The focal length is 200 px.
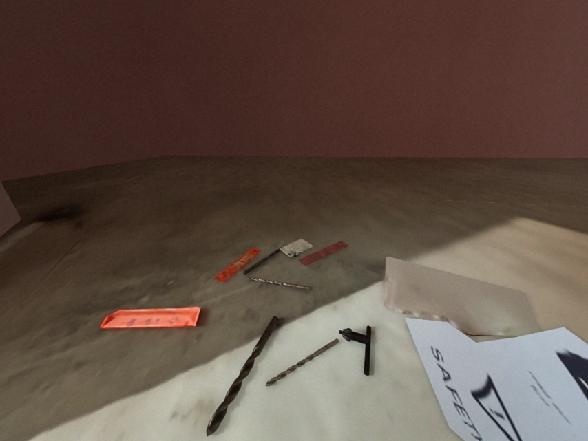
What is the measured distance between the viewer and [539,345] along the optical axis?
0.245 m

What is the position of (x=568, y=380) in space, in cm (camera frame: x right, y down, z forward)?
(26.2, 15.2, 21.5)

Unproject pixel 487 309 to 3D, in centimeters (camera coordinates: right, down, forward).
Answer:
(25.8, 11.7, 29.1)

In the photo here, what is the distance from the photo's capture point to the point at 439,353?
23.7cm

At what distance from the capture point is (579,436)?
0.592 ft

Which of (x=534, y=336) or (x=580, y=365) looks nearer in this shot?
(x=580, y=365)

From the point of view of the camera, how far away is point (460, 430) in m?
0.183

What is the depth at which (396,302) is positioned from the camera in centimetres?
30.3

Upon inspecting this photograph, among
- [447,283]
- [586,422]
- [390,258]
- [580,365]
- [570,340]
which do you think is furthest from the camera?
[390,258]

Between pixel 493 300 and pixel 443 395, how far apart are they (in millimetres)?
180

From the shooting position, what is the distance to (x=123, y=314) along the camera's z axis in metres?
0.285

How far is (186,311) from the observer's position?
11.20 inches

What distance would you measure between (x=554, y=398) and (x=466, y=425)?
94 millimetres

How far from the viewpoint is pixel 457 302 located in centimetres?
30.2

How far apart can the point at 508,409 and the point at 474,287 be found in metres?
0.172

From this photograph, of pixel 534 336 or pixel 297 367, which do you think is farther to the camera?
pixel 534 336

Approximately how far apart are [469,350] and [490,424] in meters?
0.068
